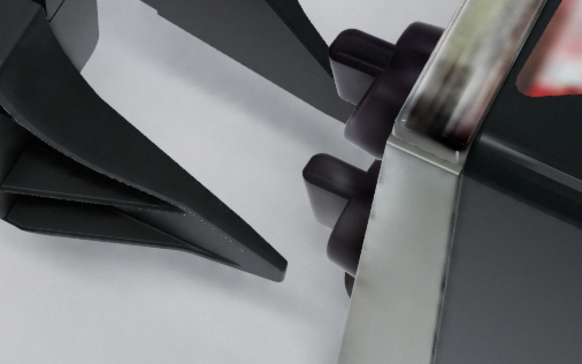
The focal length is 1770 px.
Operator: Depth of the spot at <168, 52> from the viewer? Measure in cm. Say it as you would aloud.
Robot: Fifty-nine centimetres
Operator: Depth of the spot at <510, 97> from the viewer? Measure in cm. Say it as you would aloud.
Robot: Thirty-five centimetres
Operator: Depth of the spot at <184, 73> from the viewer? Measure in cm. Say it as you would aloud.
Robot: Fifty-nine centimetres
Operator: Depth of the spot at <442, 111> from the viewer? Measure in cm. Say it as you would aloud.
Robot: Thirty-five centimetres
